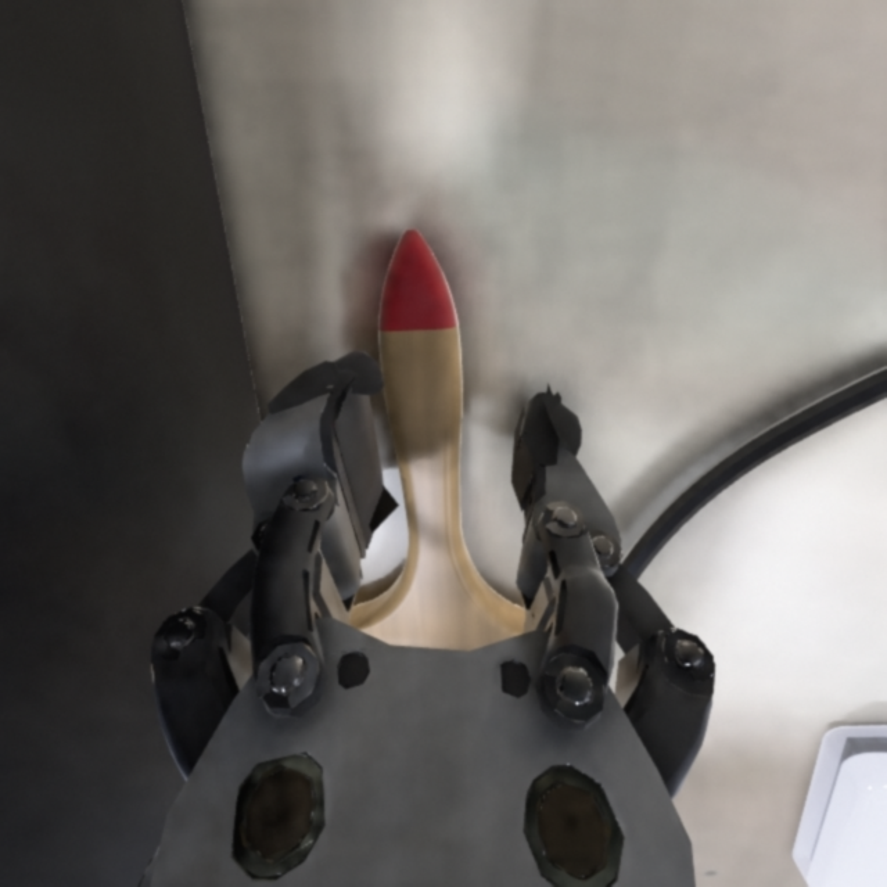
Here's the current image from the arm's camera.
the spot at 810,215 forward separation from the jaw tips along the tool axis	1.9 centimeters
range to the spot at 323,150 from gripper tips	7.9 centimeters
distance, fingertips to the spot at 783,108	10.9 centimeters
